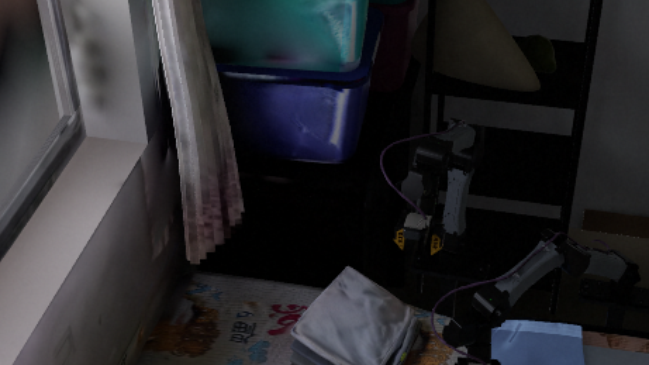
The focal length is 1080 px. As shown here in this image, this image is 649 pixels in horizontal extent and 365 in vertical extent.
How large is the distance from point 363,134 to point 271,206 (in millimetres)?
335

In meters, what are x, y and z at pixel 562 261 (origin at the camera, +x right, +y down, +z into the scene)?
(0.573, 0.189, 2.644)

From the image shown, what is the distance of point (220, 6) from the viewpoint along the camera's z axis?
104.34 inches

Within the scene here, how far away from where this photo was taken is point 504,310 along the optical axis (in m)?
2.573

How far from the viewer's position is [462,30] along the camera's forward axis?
9.889 feet

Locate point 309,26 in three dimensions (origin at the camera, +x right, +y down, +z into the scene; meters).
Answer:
(-0.038, -0.385, 2.660)

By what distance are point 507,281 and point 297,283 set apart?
0.747m

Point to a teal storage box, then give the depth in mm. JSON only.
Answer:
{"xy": [316, 10], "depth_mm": 2629}

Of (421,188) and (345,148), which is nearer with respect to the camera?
(421,188)

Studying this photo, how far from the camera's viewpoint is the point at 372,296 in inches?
112.96

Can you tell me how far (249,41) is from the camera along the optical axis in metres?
2.709

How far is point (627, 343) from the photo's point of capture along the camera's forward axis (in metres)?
2.861

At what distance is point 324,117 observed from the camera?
2.819m

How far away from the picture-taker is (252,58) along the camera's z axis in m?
2.742

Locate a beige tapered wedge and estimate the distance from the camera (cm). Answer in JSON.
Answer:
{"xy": [486, 50], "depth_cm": 303.7}

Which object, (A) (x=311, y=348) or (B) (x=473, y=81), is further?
(B) (x=473, y=81)

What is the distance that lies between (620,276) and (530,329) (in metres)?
0.269

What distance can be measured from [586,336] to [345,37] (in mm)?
1013

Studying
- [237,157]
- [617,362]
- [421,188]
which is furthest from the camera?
[237,157]
